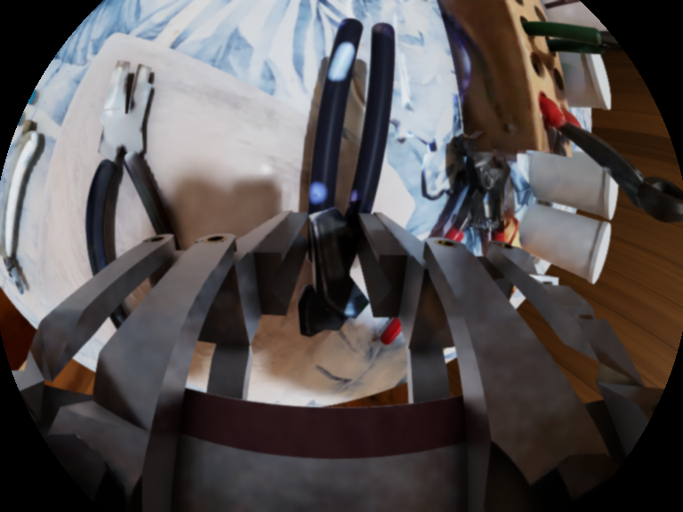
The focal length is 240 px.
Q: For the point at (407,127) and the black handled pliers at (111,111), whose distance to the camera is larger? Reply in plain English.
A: That would be the point at (407,127).
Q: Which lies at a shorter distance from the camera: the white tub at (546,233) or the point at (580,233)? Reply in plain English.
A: The closer one is the point at (580,233).
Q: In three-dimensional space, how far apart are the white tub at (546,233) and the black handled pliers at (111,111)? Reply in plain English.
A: Around 40.5 cm, point to point.
